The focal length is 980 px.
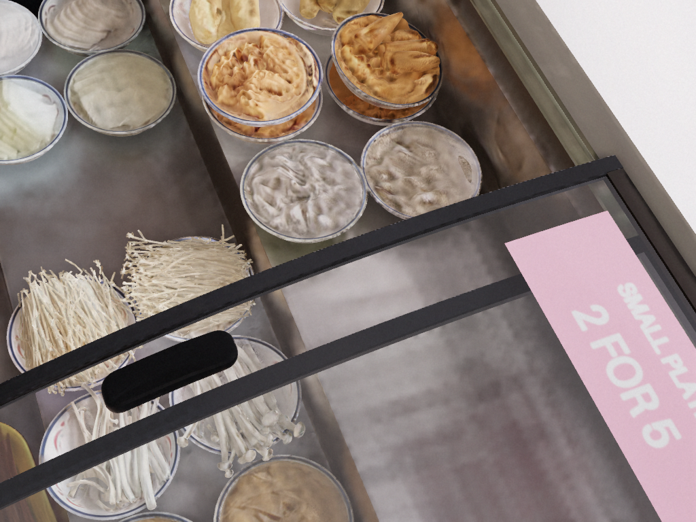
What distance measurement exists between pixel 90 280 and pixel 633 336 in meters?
0.584

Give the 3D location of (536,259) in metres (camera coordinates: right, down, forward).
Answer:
(0.167, -0.002, 0.869)

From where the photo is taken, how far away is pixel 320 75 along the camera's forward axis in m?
1.092

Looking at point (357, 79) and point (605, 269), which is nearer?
point (605, 269)

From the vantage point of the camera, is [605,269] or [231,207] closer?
[605,269]

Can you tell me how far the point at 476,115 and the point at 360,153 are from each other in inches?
5.56

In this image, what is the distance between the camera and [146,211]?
3.902 feet

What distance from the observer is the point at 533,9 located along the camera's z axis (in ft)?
3.432

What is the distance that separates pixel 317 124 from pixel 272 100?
0.113 meters

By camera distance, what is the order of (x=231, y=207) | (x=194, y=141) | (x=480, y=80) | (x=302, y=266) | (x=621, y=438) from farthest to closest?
(x=194, y=141) > (x=231, y=207) > (x=480, y=80) > (x=302, y=266) > (x=621, y=438)

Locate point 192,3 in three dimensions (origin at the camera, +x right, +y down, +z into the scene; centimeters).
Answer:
(-18.8, -31.2, 118.3)

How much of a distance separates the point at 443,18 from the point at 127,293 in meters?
0.477

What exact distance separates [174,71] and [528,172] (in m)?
0.498

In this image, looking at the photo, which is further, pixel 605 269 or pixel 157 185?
pixel 157 185

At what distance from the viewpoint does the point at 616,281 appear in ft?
2.830

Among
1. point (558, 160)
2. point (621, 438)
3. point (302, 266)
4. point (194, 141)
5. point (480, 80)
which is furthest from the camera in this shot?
point (194, 141)

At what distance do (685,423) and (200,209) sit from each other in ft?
2.095

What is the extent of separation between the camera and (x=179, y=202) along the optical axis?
120.2 centimetres

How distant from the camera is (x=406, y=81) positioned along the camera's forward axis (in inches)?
44.14

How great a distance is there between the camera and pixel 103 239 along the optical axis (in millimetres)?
1162

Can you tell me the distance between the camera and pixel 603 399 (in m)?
0.802

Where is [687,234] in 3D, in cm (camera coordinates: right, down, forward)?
(31.4, -2.5, 90.6)

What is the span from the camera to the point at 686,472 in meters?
0.774
